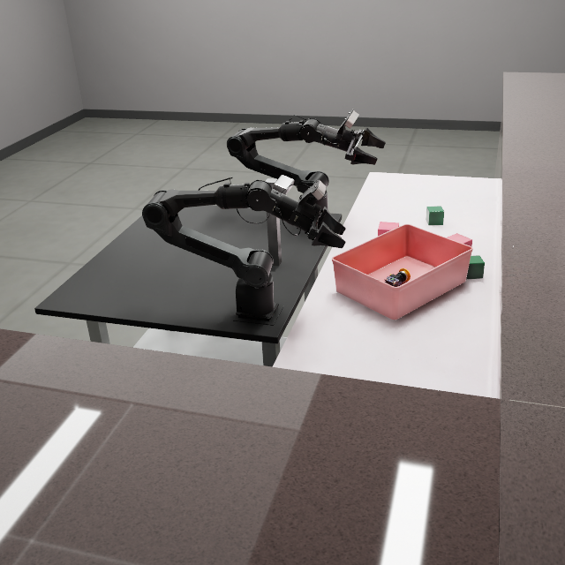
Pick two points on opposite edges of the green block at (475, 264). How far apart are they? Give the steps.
Actual size ≈ 6.7 cm
Edges: (474, 278), (477, 255)
Size in pixels = √((477 - 474)² + (278 - 255)²) = 23 px
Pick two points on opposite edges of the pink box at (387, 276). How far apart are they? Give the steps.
Actual size ≈ 35.5 cm
Edges: (346, 296), (461, 243)
Size in pixels = √((461 - 346)² + (296 - 243)²) = 127 px
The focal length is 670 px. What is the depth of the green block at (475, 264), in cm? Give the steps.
Distance from the camera = focal length × actual size / size in pixels = 670 × 6.7 / 23 = 195.2 cm
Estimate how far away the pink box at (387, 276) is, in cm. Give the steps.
Distance from the camera = focal length × actual size / size in pixels = 670 × 35.5 / 127 = 187.3 cm
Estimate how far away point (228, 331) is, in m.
1.697
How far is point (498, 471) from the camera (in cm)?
110.3
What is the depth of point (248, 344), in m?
2.442
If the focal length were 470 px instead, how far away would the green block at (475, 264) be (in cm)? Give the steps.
Distance from the camera = focal length × actual size / size in pixels = 470 × 6.7 / 23 = 136.9 cm
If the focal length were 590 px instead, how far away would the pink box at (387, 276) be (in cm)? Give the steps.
Distance from the camera = focal length × actual size / size in pixels = 590 × 35.5 / 127 = 164.9 cm
